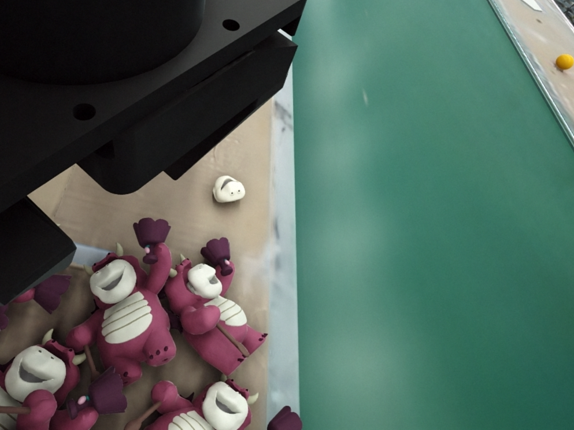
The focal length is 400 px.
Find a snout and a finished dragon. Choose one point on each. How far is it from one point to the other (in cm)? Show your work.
Snout: at (225, 186), depth ≈ 32.3 cm
Finished dragon: at (126, 314), depth ≈ 22.1 cm
Offset in the image plane ≈ 9.0 cm
Depth offset = 32.3 − 22.1 = 10.2 cm
Total distance = √(offset in the image plane² + depth offset²) = √(9.0² + 10.2²) = 13.6 cm
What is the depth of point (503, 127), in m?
0.652
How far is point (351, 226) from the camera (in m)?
0.387
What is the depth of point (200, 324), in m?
0.222
